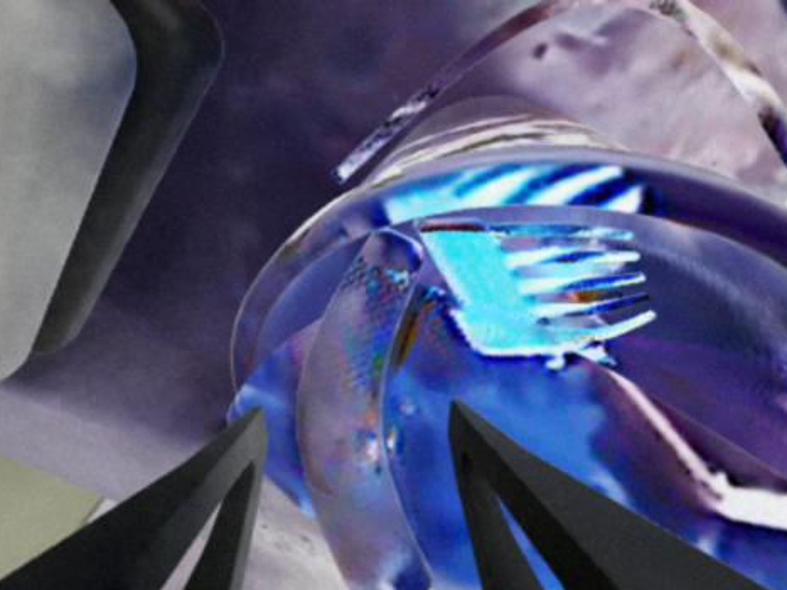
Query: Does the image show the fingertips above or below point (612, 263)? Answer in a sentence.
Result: In the image, the fingertips are below point (612, 263).
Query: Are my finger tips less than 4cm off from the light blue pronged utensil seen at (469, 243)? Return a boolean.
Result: False
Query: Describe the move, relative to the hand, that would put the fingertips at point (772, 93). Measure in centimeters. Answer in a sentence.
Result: Getting the fingertips onto point (772, 93) requires moving 12.7cm to the right, 9.0cm up and 3.8cm forward.
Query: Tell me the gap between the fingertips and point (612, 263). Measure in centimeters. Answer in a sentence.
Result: Point (612, 263) is located 27.3cm from the end effector's fingertips.
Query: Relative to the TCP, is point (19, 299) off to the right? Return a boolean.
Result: False
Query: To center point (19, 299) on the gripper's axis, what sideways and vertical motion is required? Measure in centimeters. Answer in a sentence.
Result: In the tool frame, pointing the fingers straight at point (19, 299) calls for a shift of 28.9cm to the left and 5.3cm down.
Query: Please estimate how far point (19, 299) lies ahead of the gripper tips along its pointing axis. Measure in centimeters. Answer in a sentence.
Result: Counting only the direction the gripper points, point (19, 299) is ahead of the jaw tips by 20.7cm.
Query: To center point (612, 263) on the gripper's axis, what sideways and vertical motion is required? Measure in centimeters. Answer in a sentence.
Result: The alignment correction needed for point (612, 263) in gripper coordinates is 20.4cm to the right and 1.7cm down.
